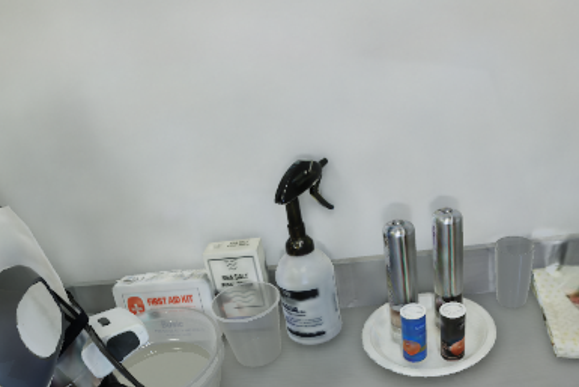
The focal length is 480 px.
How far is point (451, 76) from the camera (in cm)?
74.8
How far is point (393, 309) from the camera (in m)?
0.774
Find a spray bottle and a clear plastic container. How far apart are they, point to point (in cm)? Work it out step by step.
Spray bottle: at (318, 304), depth ≈ 79.5 cm
Clear plastic container: at (259, 336), depth ≈ 75.8 cm
Difference in the image plane ≈ 10.4 cm
Depth difference = 79.5 − 75.8 = 3.7 cm
Total distance = √(difference in the image plane² + depth difference²) = √(10.4² + 3.7²) = 11.0 cm
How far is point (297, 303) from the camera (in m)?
0.791
